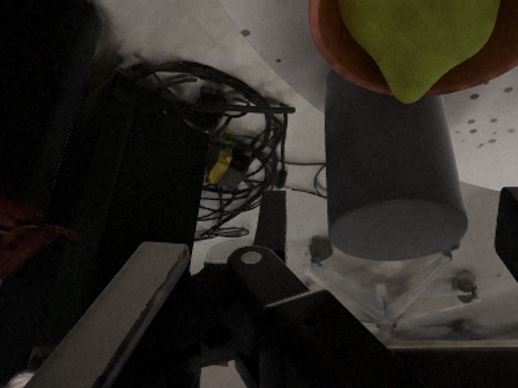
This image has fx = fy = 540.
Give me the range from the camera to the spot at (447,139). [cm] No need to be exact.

17

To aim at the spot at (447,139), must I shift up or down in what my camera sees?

up

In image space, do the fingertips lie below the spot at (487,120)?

yes

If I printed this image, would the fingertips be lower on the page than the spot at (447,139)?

yes

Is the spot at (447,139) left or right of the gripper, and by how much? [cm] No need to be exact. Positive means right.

2

